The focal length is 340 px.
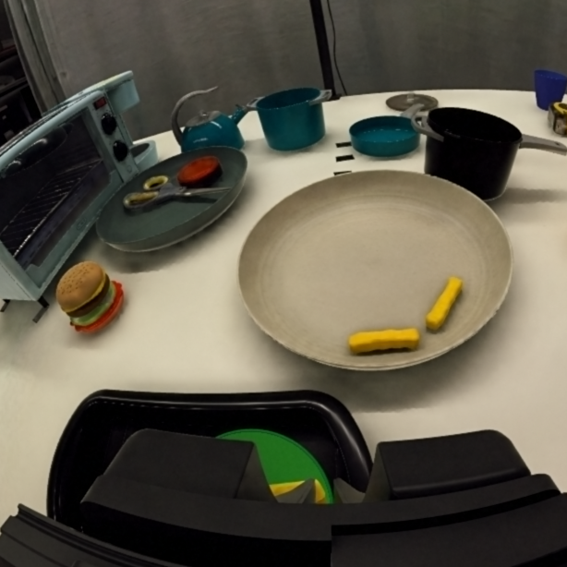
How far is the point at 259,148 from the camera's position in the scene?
0.57 m

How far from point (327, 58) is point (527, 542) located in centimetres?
81.0

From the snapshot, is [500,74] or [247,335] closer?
[247,335]

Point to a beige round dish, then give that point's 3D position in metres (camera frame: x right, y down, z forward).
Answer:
(354, 283), at (0.063, 0.001, 0.299)

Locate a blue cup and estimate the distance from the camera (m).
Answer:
(550, 83), 0.428 m

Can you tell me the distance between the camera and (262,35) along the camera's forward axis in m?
0.83

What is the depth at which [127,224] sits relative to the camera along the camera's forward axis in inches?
19.35

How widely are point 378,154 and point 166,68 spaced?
0.90m

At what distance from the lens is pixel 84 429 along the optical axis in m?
0.24

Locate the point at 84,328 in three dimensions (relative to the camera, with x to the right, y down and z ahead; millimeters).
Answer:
(-226, 52, 338)

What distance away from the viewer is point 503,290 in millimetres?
221

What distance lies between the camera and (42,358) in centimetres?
34.3

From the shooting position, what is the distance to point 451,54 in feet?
2.52

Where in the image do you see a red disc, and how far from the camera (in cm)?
(188, 174), 50.4 cm

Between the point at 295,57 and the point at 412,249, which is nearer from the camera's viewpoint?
the point at 412,249

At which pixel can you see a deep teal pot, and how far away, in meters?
[280, 114], 0.481 meters

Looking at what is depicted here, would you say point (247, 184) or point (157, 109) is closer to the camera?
point (247, 184)

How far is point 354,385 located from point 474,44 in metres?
1.07

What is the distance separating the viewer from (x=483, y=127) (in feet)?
1.14

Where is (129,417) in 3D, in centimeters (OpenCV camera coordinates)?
(-13.5, 11.6, 25.9)

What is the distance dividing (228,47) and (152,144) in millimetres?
509

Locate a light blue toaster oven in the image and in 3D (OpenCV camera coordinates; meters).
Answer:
(34, 200), at (-0.341, -0.103, 0.366)

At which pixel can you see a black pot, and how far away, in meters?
(477, 135), 0.359 meters
